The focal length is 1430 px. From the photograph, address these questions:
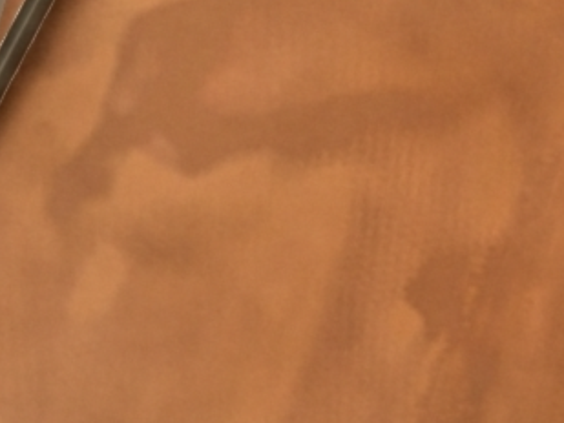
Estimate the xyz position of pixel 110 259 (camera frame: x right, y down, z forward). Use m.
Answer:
(-0.030, 0.008, 0.248)

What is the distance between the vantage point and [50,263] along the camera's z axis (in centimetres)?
24.7

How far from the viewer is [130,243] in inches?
9.77

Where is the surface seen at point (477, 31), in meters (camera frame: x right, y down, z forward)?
(0.035, -0.032, 0.253)

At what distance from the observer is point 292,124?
0.822ft

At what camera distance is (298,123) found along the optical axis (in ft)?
0.82

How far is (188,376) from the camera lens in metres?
0.25

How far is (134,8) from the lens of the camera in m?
0.25

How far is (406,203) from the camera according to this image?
0.828 feet

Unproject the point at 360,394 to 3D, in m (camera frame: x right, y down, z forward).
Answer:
(0.014, 0.033, 0.252)

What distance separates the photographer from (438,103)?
25.3 cm

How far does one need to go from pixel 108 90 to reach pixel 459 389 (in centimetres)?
8.1

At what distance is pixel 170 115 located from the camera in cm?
24.9
